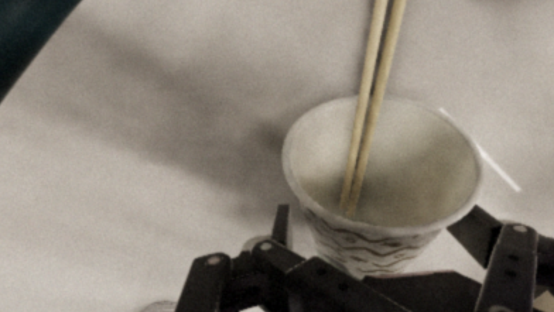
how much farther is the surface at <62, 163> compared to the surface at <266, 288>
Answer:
9.3 cm.
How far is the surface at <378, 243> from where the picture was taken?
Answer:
11.0 cm.
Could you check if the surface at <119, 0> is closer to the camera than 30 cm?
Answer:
Yes.
